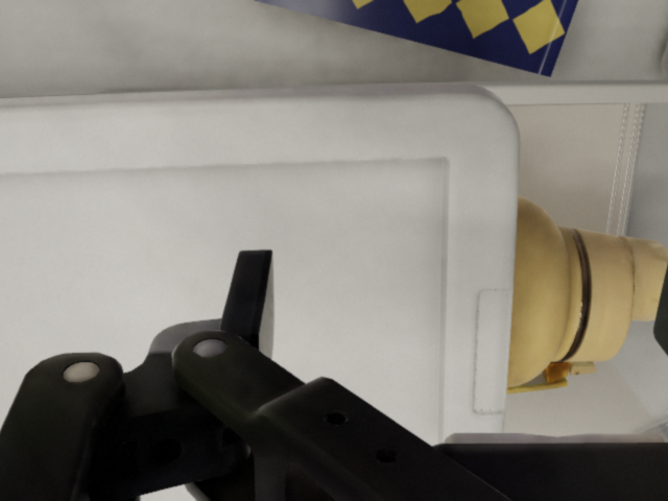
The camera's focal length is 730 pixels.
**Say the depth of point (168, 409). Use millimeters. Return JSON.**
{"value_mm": 108}

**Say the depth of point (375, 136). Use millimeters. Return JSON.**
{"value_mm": 243}

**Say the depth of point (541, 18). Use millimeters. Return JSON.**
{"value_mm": 310}

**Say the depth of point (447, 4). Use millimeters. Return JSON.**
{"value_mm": 306}

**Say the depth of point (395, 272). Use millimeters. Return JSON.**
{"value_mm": 270}

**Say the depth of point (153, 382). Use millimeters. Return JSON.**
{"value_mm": 114}

